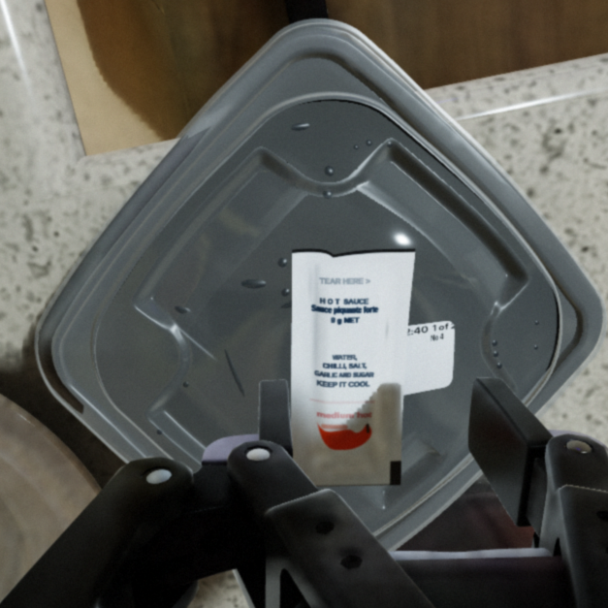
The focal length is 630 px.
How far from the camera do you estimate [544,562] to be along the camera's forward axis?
9.4 cm

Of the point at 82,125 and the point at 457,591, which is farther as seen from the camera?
the point at 82,125

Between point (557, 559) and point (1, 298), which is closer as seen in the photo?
point (557, 559)

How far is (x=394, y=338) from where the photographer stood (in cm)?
20.7

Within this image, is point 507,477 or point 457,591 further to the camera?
point 507,477

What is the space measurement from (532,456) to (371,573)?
0.213ft

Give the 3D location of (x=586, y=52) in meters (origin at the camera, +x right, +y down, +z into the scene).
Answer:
(0.482, -0.428, 1.090)

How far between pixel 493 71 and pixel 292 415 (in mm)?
1030

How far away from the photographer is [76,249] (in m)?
0.264

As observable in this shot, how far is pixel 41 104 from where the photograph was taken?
25.0 centimetres

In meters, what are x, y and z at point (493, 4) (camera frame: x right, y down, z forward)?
(0.313, -0.496, 1.059)

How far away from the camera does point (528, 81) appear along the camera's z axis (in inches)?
10.38

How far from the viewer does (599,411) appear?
30.2 cm

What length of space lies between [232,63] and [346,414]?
3.144 ft

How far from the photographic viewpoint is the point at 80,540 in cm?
9.5

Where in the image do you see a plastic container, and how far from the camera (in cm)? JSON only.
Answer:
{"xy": [64, 303], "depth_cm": 20.7}

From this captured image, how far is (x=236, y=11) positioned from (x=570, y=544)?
3.552 feet

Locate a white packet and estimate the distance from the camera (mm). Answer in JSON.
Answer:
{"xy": [326, 405], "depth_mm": 209}

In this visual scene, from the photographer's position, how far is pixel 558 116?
0.264 m
